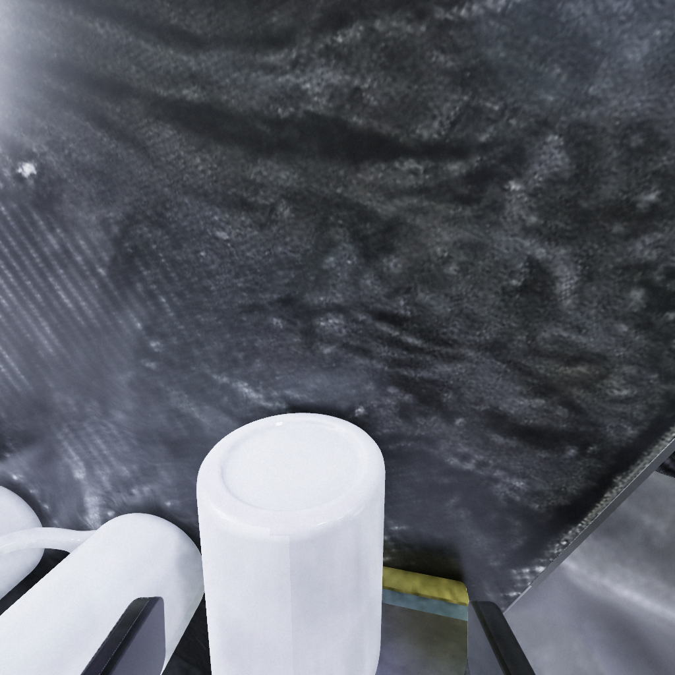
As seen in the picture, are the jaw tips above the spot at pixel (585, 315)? No
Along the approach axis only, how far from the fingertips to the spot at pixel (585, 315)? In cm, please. 1.9 centimetres
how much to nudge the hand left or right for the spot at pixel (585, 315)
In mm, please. 99 millimetres right
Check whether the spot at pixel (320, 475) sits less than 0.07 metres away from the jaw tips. Yes
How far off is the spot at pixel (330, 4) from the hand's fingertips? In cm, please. 19.6 centimetres
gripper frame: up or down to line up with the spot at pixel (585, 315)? Up
